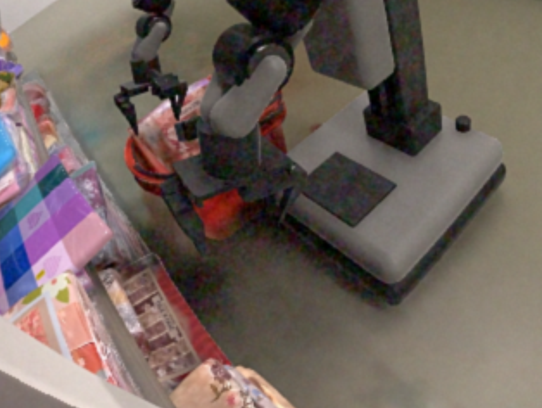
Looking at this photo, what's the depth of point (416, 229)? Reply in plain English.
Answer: The camera is separated from point (416, 229) by 31.8 inches.
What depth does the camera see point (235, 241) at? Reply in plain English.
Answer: The image puts point (235, 241) at a depth of 47.3 inches.
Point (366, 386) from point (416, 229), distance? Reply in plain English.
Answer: The straight-line distance between point (366, 386) and point (416, 229) is 14.0 inches.
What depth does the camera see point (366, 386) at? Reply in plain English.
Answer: In camera coordinates, point (366, 386) has a depth of 31.9 inches.
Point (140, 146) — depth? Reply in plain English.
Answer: Point (140, 146) appears at a camera distance of 45.9 inches.
